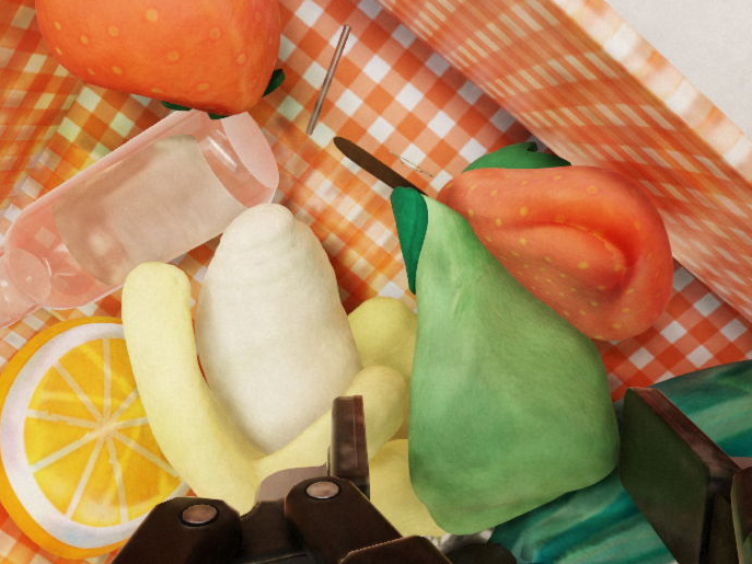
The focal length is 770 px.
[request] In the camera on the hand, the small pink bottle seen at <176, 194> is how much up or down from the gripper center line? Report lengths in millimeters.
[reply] up by 46
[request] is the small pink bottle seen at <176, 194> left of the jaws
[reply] yep
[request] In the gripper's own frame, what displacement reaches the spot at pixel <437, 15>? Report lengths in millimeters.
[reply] left by 13, up by 84 and forward by 7
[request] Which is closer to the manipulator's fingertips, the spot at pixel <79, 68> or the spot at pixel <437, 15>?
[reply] spot at pixel <437, 15>
